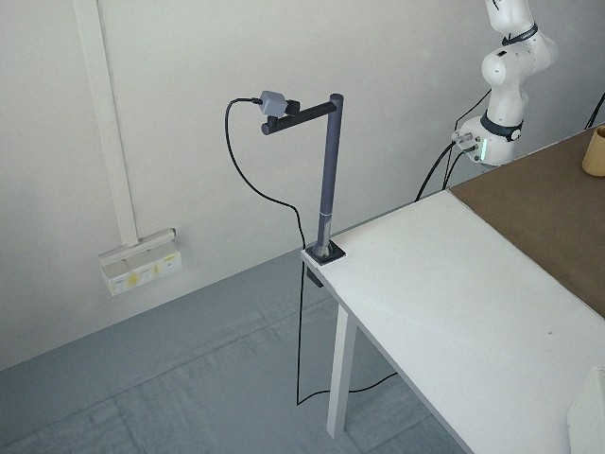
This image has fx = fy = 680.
What distance is the spot at pixel (600, 430) from the camera at?
Options: 1.8m | 1.2m
Answer: 1.2m
What distance is the spot at pixel (492, 160) from the camera at?
Options: 2.2m | 1.2m
Answer: 2.2m
What distance is the spot at pixel (544, 226) from the camera at?
Options: 0.4m | 0.9m | 3.9m | 1.8m
Answer: 1.8m
What distance is the spot at pixel (532, 192) from the camera at?
Options: 8.4m | 17.6m | 4.0m | 1.9m
Answer: 1.9m
What distance is the spot at pixel (454, 429) from the camera at?
Options: 1.4m | 2.7m
Answer: 1.4m
What distance is the spot at pixel (488, 155) from the camera at?
Options: 4.3m | 2.2m | 8.5m | 1.1m
Answer: 2.2m
